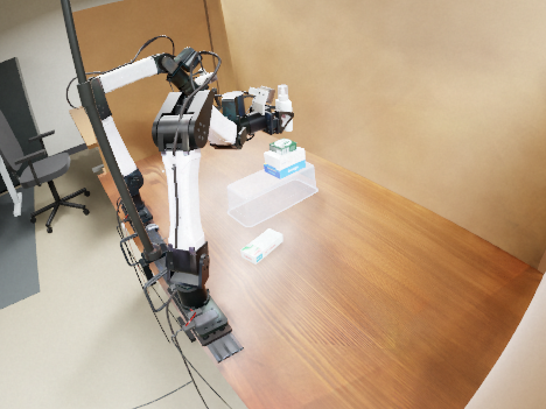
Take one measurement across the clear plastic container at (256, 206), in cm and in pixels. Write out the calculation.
Physical size ≈ 31.7 cm
Edge pixels: (227, 211), (314, 172)
Size in the image = √((314 - 227)² + (211 - 172)²) = 95 px
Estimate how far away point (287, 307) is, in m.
0.723
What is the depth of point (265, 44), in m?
1.336
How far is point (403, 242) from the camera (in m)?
0.840
